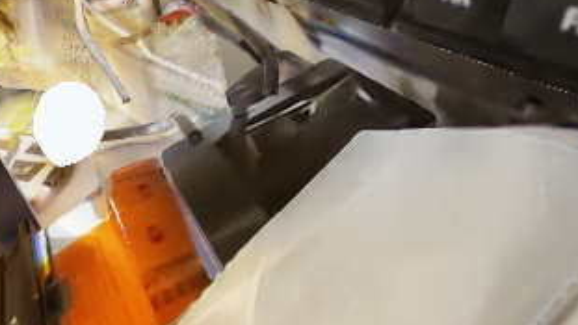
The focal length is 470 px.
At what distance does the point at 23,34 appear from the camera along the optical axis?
22.4cm

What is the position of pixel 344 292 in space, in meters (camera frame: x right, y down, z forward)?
(0.010, 0.026, 0.096)

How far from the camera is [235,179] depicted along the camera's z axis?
0.136m

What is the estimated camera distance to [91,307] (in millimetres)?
120

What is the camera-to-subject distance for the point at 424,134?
0.395ft

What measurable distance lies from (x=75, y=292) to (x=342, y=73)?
107 millimetres

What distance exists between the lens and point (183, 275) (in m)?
0.122

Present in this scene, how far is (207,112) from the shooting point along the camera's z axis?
23.9 cm

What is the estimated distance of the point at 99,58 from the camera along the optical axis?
15.7cm

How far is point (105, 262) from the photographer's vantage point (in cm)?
12.9

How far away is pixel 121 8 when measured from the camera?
195 millimetres

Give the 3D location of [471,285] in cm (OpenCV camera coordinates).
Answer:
(3.1, 2.1, 8.7)

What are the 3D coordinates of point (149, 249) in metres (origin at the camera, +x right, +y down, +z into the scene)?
(-0.040, 0.024, 0.129)
